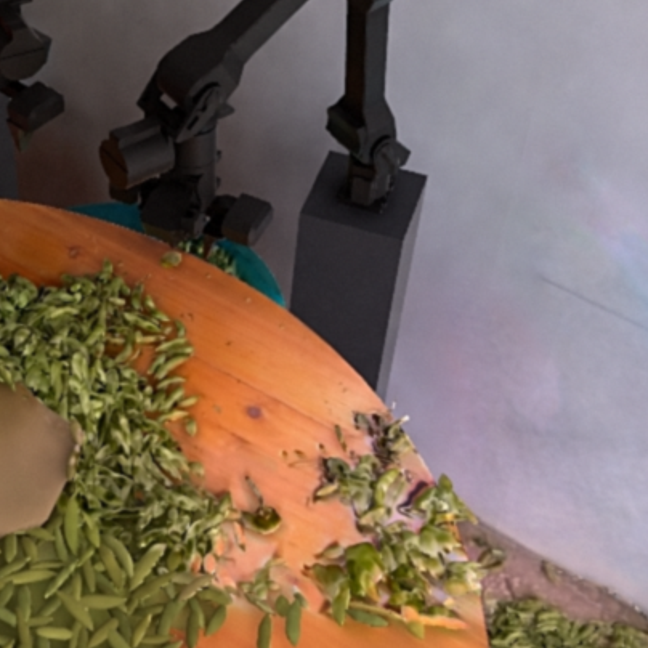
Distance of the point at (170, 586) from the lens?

Around 132 cm.

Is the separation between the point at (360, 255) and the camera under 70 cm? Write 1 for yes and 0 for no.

0

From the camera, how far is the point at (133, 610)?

Around 129 cm.

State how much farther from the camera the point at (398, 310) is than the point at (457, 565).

Around 57 cm.

